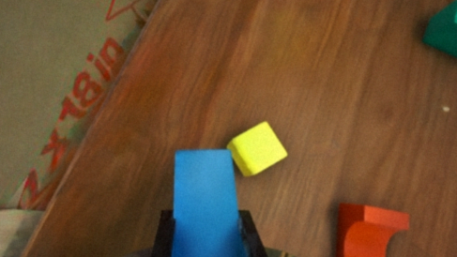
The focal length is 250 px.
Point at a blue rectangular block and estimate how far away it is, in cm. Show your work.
Pixel: (199, 236)
Endpoints: (175, 219), (236, 219)
Apparent span = 236 - 175 = 61 px
Actual span: about 2.6 cm
Depth = focal length * actual span / apparent span = 250 * 2.6 / 61 = 10.7 cm
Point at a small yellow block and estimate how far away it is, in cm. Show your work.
Pixel: (253, 155)
Endpoints: (235, 161), (276, 137)
Apparent span = sqrt((276 - 235)^2 + (161 - 137)^2) = 48 px
Actual span: about 3.6 cm
Depth = focal length * actual span / apparent span = 250 * 3.6 / 48 = 18.8 cm
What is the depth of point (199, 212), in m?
0.11
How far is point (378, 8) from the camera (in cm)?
23.2
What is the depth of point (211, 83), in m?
0.21
